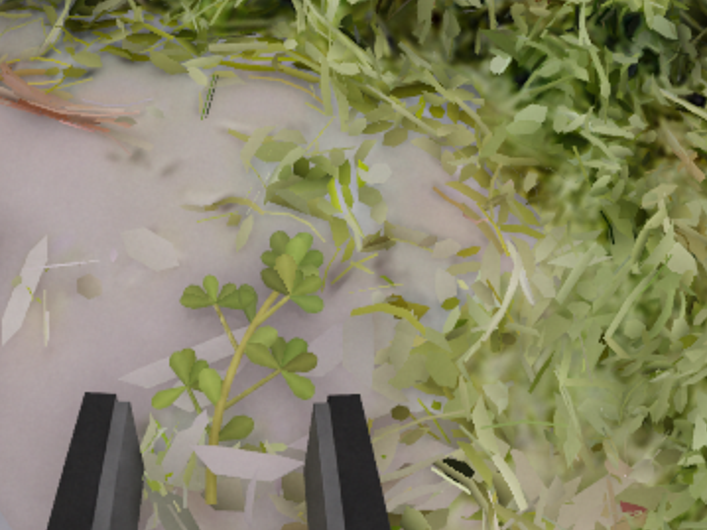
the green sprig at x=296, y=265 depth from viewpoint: 14.9 cm
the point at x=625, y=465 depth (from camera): 15.4 cm
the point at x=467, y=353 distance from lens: 15.2 cm
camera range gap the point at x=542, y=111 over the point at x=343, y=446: 6.7 cm
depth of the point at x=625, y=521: 14.5 cm
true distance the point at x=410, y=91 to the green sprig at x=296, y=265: 7.5 cm
